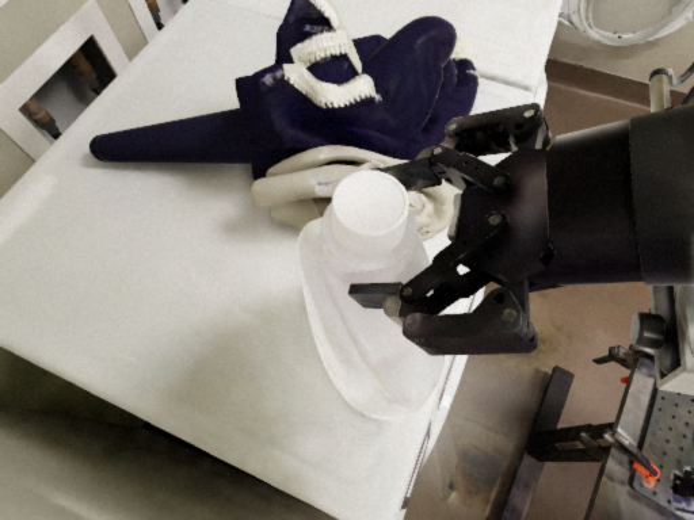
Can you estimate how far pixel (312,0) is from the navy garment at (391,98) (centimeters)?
14.3 cm
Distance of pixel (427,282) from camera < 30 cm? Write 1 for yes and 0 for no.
1
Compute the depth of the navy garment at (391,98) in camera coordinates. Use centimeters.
52.6 cm
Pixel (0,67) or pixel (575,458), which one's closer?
pixel (0,67)
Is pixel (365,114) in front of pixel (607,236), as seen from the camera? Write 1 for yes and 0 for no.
0
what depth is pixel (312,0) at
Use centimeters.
48.2 cm
